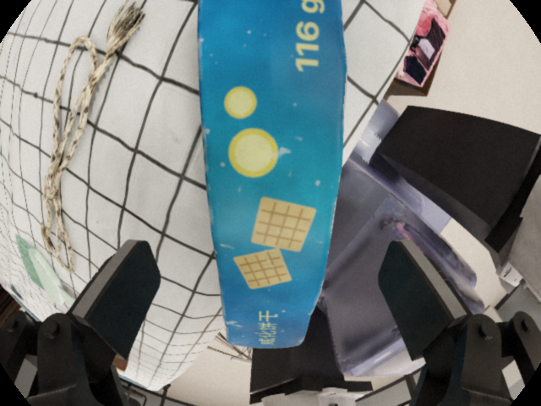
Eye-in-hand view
Aiming the tool tip at the point at (176, 134) without moving forward requires 5.2 centimetres left and 3.7 centimetres up.
Aiming the tool tip at the blue cookie box seen at (287, 104) without moving forward requires 0.6 centimetres right and 5.0 centimetres up.
Aiming the tool tip at the knotted beige rope without moving forward requires 8.9 centimetres left and 10.5 centimetres up.
Aiming the tool tip at the green brush without moving forward requires 31.1 centimetres left and 14.2 centimetres down.
Aiming the tool tip at the point at (104, 122) without moving forward requires 10.9 centimetres left and 5.1 centimetres up.
Aiming the tool tip at the point at (505, 139) without moving forward requires 30.0 centimetres right and 5.8 centimetres up.
The approach-axis offset between the TCP and the blue cookie box seen at (287, 104) is 0.8 centimetres.
